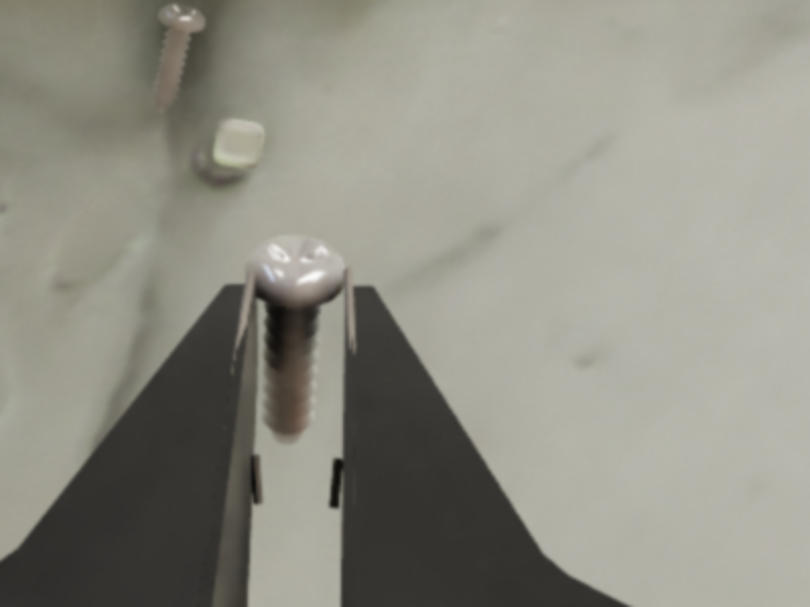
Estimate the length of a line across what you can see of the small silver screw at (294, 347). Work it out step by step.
Physical span ≈ 1.4 cm
Opposite edges: (294, 235), (294, 442)
Span in the image = 442 − 235 = 207 px
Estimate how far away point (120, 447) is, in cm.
4.7
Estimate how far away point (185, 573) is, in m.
0.04
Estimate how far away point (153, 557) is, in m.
0.04
